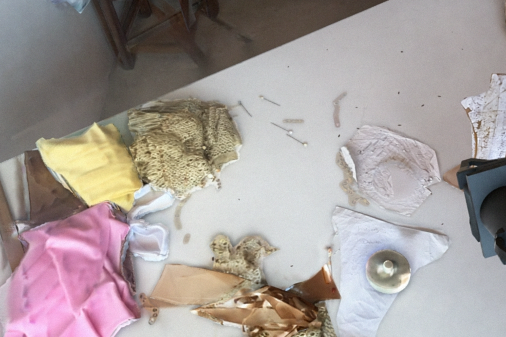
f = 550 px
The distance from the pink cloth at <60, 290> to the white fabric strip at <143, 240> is 0.152 meters.
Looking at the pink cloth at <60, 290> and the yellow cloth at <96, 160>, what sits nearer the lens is the pink cloth.
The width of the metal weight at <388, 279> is 0.068 meters.
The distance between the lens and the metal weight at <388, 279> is 0.837 meters.
